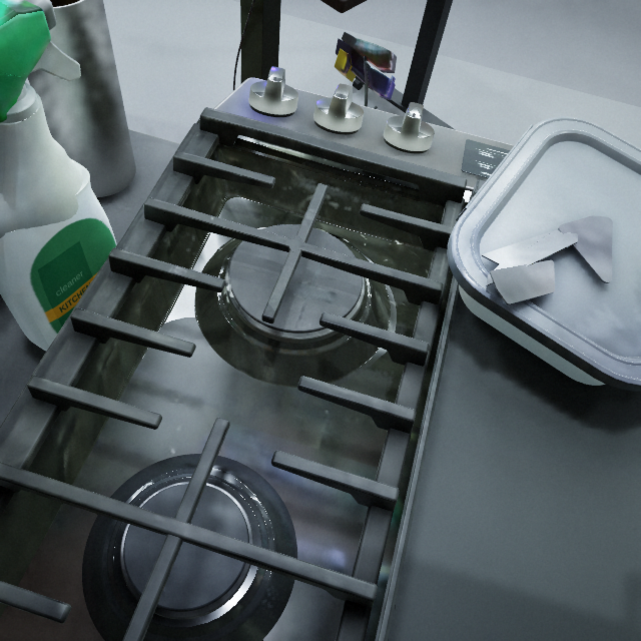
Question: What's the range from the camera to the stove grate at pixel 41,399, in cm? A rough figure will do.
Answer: 41 cm

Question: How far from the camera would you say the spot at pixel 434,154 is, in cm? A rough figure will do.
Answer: 61 cm

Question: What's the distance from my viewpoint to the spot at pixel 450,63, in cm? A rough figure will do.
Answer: 228 cm

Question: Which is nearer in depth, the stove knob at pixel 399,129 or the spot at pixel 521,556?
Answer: the spot at pixel 521,556

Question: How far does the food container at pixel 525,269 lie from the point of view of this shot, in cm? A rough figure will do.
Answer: 41 cm

